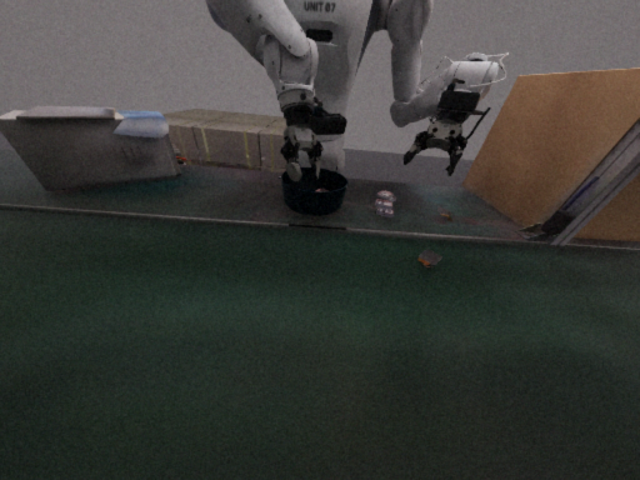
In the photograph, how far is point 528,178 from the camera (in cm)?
55.7

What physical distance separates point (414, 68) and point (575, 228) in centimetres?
63.4

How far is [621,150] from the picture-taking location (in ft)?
1.291

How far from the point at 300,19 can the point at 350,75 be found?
188mm

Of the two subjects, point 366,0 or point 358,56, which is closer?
point 366,0

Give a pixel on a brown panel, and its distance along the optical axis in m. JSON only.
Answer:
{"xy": [534, 155], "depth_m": 0.545}

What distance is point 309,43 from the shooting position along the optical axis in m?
0.415

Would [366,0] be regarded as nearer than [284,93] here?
No

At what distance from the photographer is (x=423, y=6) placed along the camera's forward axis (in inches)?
20.48

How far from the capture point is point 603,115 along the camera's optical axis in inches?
16.49

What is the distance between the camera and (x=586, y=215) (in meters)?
0.455

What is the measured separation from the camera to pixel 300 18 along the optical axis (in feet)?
1.609

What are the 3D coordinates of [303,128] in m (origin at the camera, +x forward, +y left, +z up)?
(0.459, 0.038, 0.253)

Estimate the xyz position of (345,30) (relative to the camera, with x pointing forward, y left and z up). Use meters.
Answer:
(0.510, -0.064, 0.526)

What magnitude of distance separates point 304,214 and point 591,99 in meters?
0.675

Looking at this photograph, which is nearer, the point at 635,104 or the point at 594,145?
the point at 635,104

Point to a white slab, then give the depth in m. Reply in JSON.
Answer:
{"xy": [53, 114], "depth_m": 0.455}

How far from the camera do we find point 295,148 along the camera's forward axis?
0.452 m

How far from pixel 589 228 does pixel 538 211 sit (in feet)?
0.433
